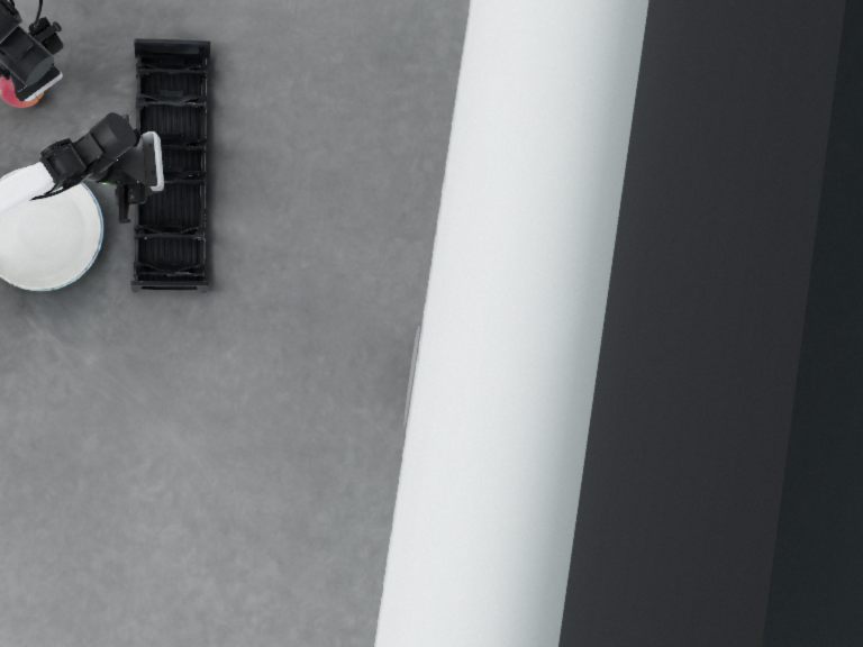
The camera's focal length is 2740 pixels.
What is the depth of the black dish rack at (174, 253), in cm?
453.7
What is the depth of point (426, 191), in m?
4.458
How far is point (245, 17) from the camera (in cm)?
446.5
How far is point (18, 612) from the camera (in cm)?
431.5
